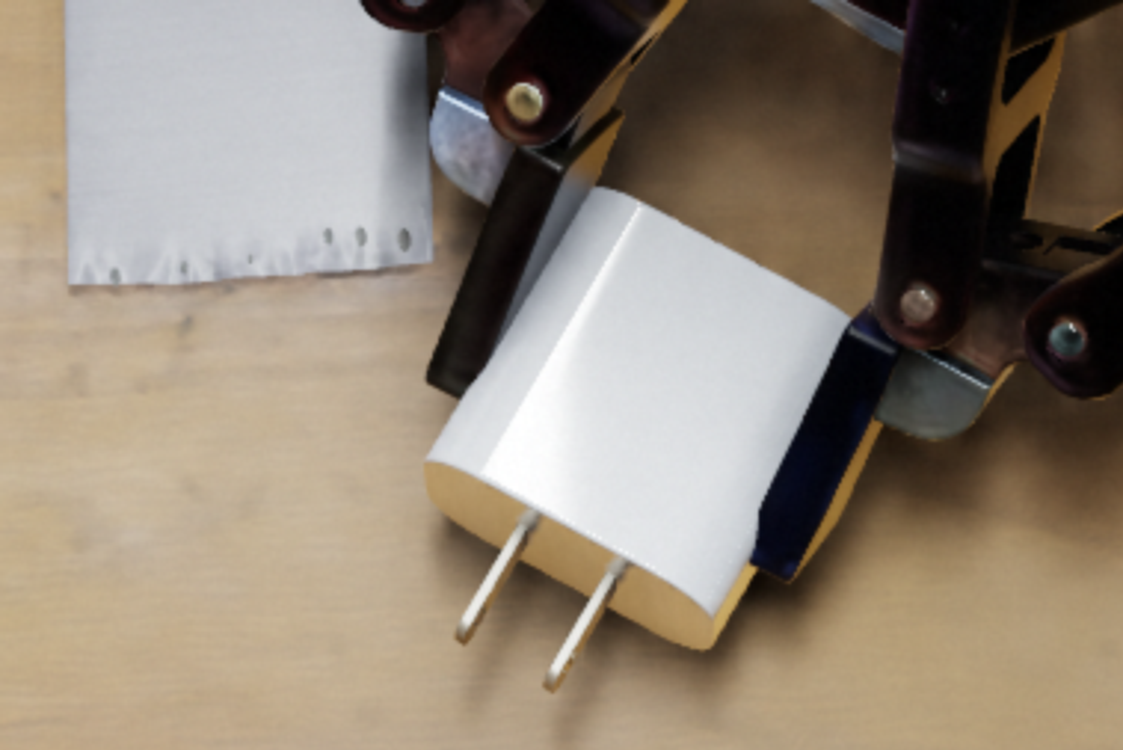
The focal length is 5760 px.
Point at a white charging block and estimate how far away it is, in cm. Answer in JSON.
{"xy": [623, 348], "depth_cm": 71.6}
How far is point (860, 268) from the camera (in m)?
0.754
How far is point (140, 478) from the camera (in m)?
0.739
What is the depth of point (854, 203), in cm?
75.6
